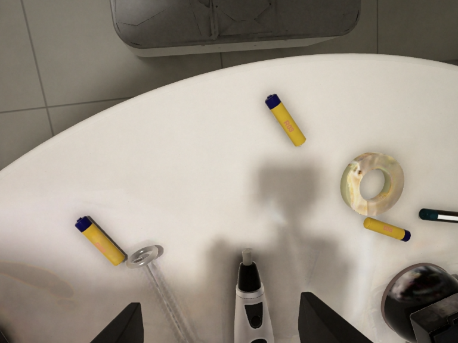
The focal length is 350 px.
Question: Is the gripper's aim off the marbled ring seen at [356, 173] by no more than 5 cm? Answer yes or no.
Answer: No

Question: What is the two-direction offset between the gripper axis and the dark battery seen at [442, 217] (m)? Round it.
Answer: 0.19 m to the right, 0.06 m down

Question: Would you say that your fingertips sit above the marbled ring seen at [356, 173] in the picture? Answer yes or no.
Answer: No

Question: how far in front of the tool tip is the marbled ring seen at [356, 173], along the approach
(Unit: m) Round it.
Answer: 0.16 m

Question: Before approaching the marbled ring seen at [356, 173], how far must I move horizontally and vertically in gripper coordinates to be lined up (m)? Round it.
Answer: 0.11 m to the right, 0.02 m down

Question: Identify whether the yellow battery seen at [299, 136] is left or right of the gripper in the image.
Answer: Right

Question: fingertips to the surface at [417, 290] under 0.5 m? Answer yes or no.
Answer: Yes

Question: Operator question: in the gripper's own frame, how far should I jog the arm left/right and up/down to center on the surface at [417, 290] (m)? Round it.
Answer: 0.16 m to the right, 0.12 m down

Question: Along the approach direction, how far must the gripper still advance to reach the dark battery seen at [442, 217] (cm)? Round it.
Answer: 16 cm

